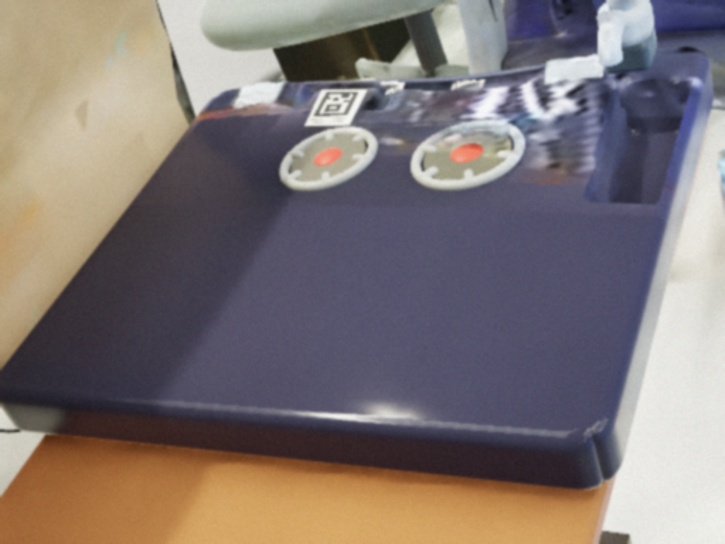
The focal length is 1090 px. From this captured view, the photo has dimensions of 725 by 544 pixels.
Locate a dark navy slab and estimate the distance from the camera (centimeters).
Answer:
(492, 336), 66.5 centimeters

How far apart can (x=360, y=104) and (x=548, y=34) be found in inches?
15.14

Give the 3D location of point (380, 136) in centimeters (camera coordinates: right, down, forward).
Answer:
(1.4, -11.0, 89.0)

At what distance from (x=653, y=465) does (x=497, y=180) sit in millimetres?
720

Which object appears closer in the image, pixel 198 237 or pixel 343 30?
pixel 198 237

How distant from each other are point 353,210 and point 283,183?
87mm

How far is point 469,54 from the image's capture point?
1.217m

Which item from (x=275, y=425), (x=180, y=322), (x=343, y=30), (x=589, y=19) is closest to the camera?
(x=275, y=425)

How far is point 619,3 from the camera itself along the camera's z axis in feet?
2.652

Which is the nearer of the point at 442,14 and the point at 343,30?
the point at 343,30

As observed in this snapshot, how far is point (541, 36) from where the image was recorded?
48.90 inches

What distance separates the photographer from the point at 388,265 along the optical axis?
753 mm

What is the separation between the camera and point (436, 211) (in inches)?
30.73

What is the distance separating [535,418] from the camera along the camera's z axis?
60.3cm

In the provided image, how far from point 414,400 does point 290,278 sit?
6.85 inches

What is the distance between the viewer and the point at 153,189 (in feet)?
3.143

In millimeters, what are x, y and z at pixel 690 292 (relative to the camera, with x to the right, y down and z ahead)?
(478, 30, 1589)

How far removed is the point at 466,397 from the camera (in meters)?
0.633
